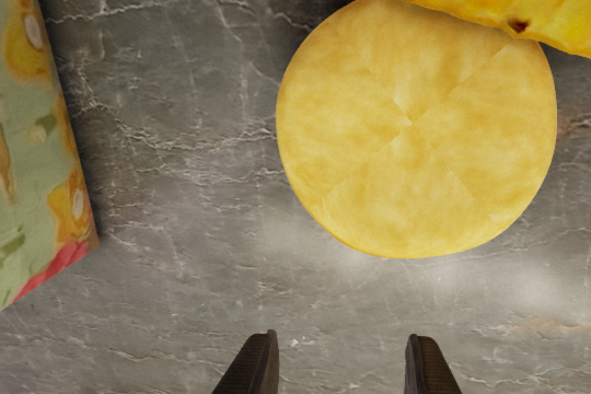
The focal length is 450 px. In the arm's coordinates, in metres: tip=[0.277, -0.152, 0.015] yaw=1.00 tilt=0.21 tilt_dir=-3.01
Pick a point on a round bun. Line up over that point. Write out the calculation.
Round bun: at (380, 127)
Going straight down, the gripper lands at: (367, 235)
Gap right in the image ≈ 0.001 m
Gap up in the image ≈ 0.035 m
Image right, in the arm's axes = (cos(yaw), sin(yaw)) = (cos(1.00), sin(1.00)) = (0.540, 0.841)
Image up, in the arm's axes = (-sin(yaw), cos(yaw)) = (-0.841, 0.540)
Move = gap right × image right + gap up × image up = 0.001 × (0.540, 0.841) + 0.035 × (-0.841, 0.540) = (-0.029, 0.020) m
Goal = tip + move = (0.277, -0.152) + (-0.029, 0.020) = (0.248, -0.132) m
Distance to move = √((-0.029)² + 0.020²) = 0.035 m
Lined up before moving (within 0.02 m)? 0.035 ≥ 0.02, so no
